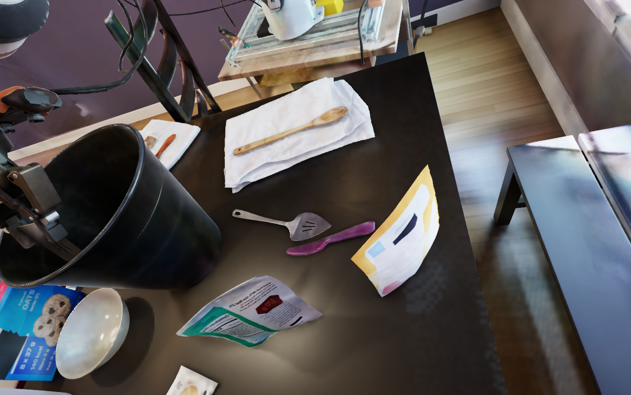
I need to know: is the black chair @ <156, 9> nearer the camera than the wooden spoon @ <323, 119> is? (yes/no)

no

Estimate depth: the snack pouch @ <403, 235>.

37.0 cm

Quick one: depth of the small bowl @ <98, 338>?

64.4 cm

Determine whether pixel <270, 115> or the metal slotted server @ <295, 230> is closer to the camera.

the metal slotted server @ <295, 230>

